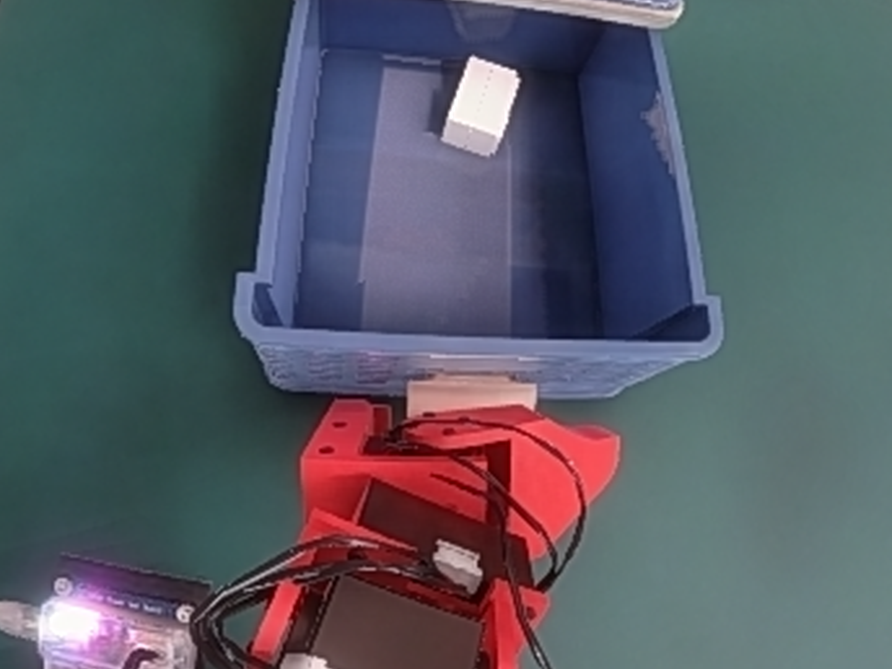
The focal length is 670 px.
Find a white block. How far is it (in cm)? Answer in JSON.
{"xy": [478, 92], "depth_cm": 24.1}
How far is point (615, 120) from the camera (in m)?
0.23
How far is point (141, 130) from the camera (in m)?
0.24
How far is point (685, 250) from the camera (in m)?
0.17
